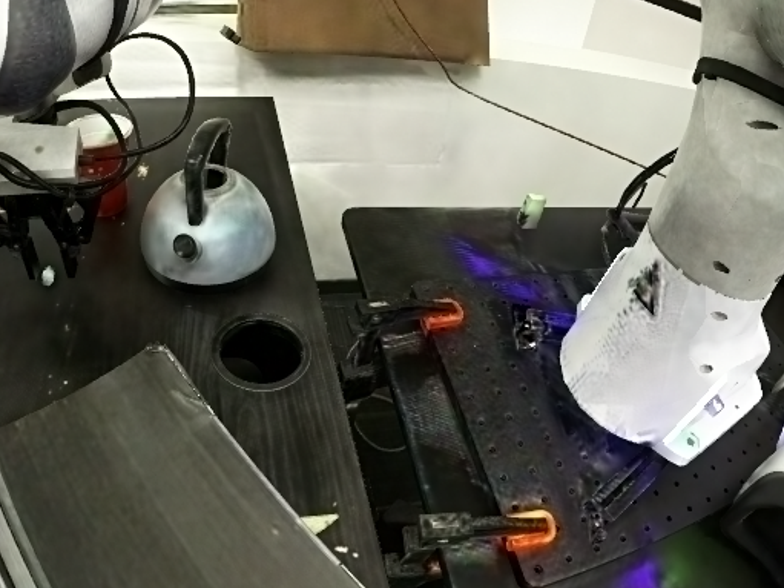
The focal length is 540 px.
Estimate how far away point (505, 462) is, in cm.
35.7
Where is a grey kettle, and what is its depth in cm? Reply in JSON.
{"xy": [214, 234], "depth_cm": 47.4}
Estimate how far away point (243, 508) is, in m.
0.293
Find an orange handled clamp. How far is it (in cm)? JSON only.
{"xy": [367, 378], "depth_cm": 48.9}
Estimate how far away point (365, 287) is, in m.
0.520
